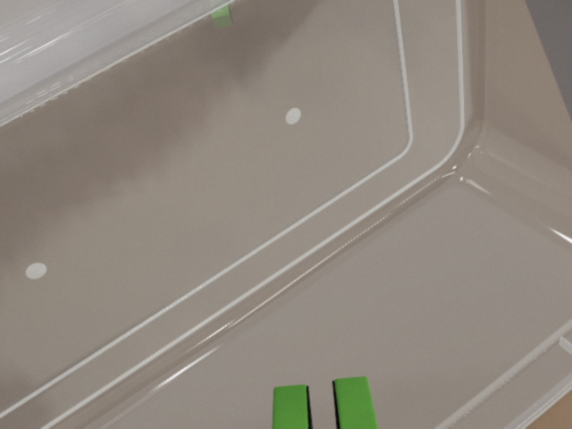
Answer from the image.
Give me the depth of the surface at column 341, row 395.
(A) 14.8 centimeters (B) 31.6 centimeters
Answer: A
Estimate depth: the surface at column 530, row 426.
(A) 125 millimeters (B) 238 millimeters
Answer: B
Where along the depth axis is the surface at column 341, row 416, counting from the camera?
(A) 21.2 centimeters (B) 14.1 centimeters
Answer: B
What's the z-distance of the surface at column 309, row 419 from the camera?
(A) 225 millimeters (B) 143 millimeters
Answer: B
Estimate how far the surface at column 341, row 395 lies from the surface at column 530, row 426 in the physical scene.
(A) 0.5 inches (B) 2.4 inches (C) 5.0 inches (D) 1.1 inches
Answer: C
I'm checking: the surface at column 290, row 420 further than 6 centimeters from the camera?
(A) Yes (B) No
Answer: A
